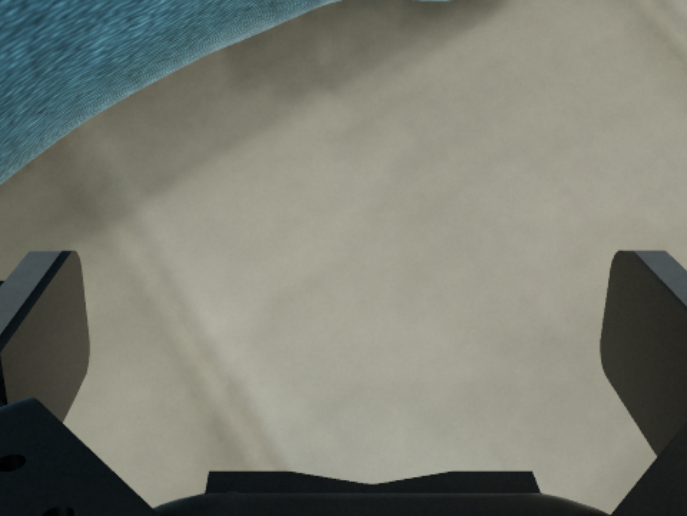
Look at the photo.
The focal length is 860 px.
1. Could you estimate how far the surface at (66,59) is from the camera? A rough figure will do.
18 cm
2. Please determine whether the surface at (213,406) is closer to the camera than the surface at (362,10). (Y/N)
Y
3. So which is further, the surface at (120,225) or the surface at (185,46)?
The surface at (120,225)
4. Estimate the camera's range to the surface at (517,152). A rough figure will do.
28 cm
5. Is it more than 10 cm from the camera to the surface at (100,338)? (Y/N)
Y
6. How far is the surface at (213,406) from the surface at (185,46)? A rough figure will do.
10 cm
